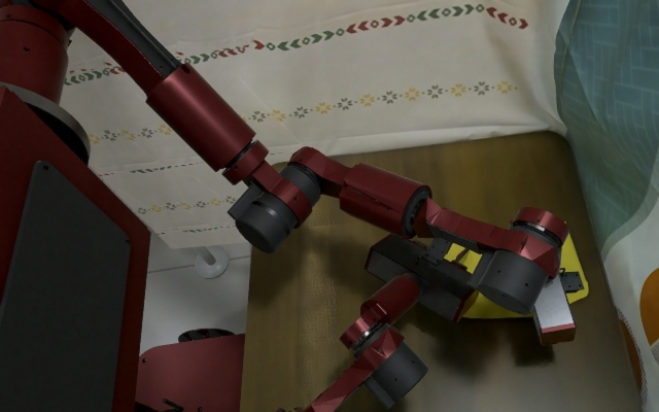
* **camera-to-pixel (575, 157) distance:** 102.2 centimeters
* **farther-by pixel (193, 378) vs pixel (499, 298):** 78.0 centimeters
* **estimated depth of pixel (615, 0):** 65.9 centimeters
